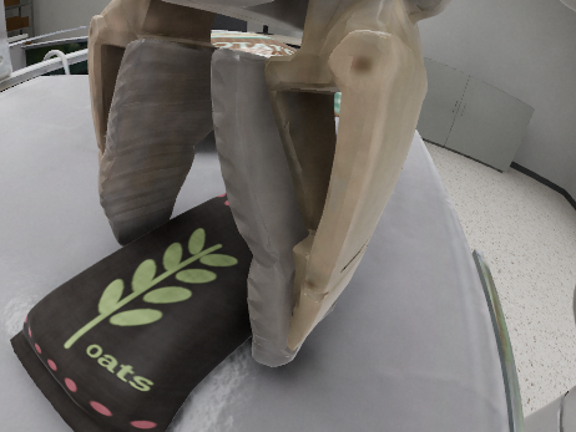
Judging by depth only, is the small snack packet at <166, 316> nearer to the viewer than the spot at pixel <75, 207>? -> Yes.
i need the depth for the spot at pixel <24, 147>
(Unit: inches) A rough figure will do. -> About 7 inches.
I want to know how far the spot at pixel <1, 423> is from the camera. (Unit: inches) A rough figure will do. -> About 2 inches.
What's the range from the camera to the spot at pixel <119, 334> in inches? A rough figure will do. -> About 3 inches.
